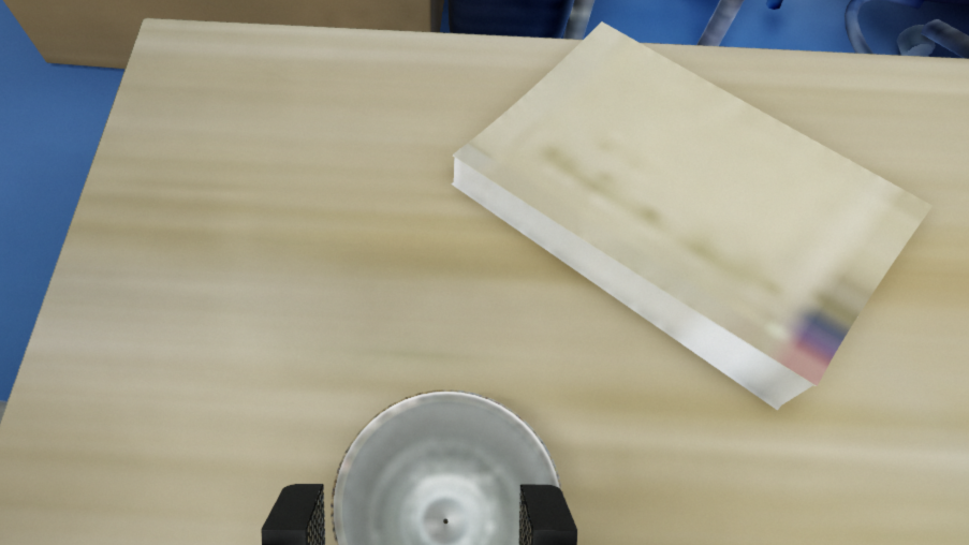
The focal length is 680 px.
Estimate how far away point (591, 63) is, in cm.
36.9
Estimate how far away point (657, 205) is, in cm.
32.5
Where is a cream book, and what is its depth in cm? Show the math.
Position in the image: (581, 161)
Opposite edges: (523, 95), (860, 311)
Size in the image = √((860 - 523)² + (311 - 95)²) = 400 px
Actual size ≈ 18.9 cm
Distance from the camera = focal length · actual size / size in the image = 680 · 18.9 / 400 = 32.1 cm
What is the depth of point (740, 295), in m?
0.298
